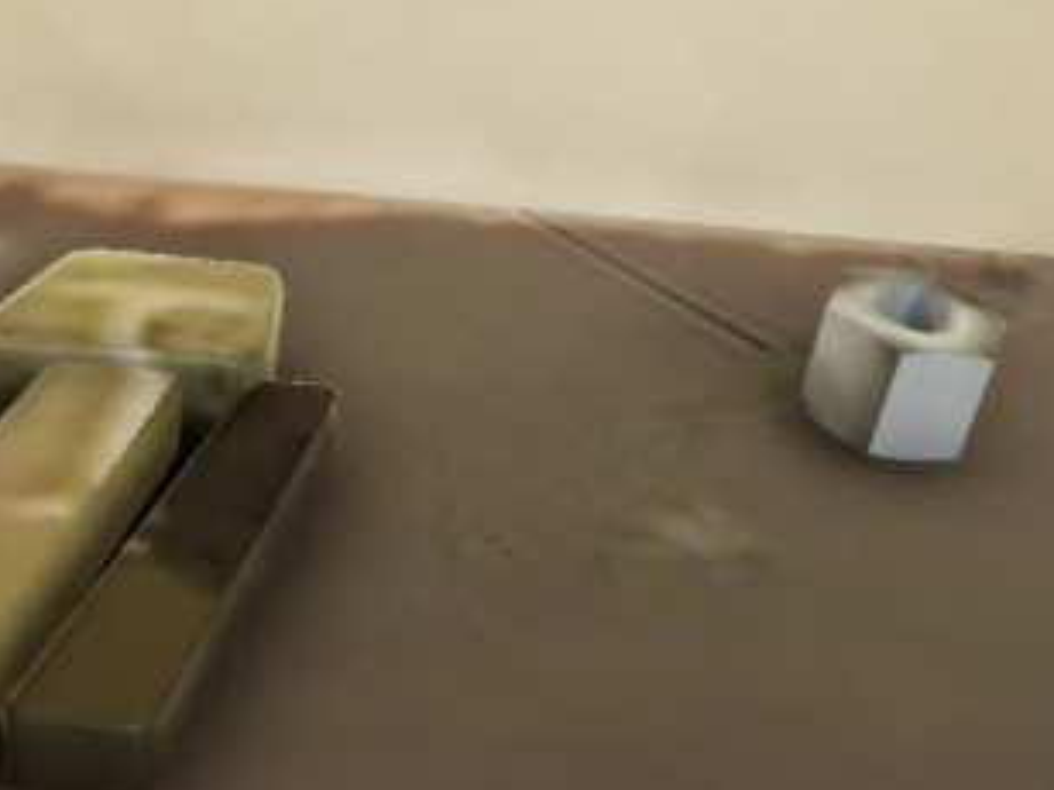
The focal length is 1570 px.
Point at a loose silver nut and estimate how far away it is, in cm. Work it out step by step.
Pixel: (897, 341)
Endpoints: (817, 337), (981, 391)
Span in pixels = sqrt((981 - 817)**2 + (391 - 337)**2) = 173 px
True span ~ 1.9 cm
Distance = focal length * true span / span in pixels = 1570 * 1.9 / 173 = 17.2 cm
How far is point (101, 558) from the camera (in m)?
0.146
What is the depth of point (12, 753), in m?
0.122
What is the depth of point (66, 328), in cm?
15.8
